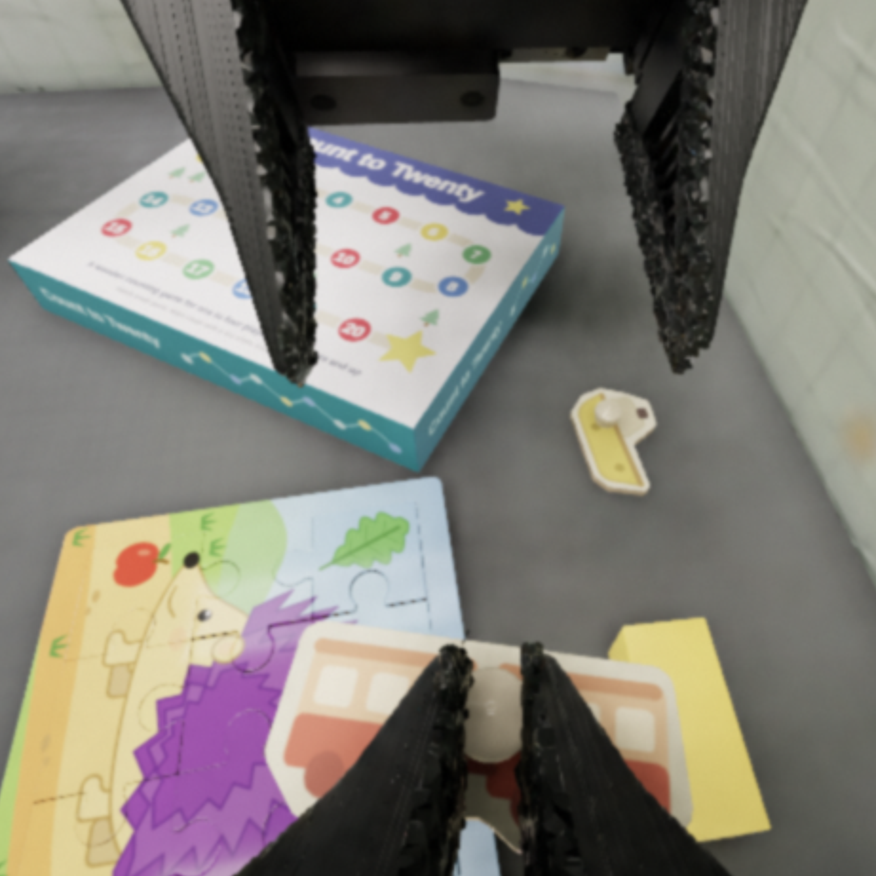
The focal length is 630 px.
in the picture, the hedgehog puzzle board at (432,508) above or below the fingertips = above
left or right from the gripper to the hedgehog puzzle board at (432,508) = left
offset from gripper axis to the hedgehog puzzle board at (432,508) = 2.9cm to the left; 5.5cm down
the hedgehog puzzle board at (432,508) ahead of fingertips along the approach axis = 15.1cm
